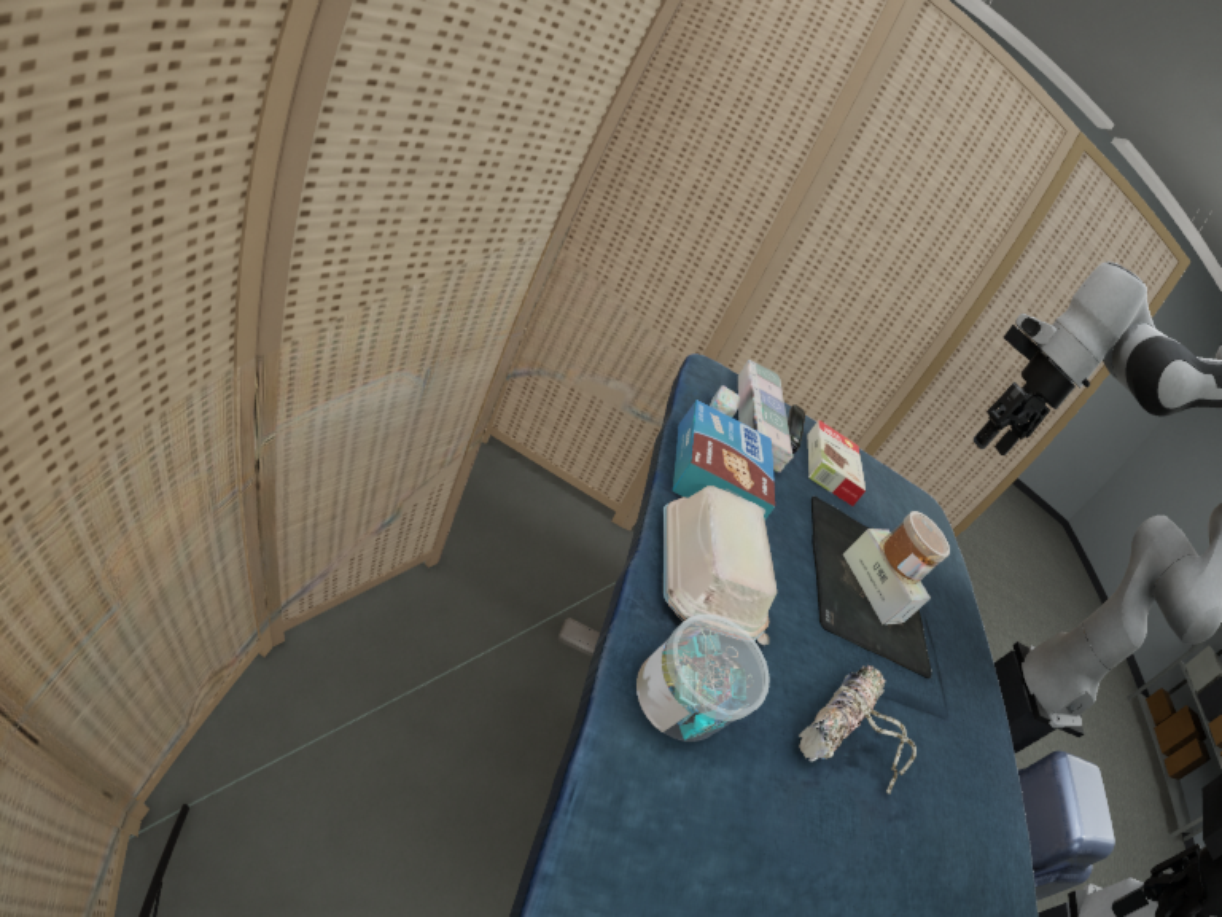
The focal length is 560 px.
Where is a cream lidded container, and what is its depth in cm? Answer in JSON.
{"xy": [719, 530], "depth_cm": 59.1}
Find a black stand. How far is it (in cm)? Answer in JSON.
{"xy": [175, 831], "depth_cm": 59.4}
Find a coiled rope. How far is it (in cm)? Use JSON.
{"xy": [842, 709], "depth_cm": 51.1}
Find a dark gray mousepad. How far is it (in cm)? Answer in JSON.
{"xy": [844, 594], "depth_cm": 71.5}
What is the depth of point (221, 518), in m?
0.647
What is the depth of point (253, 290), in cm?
49.4
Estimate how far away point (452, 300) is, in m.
0.773
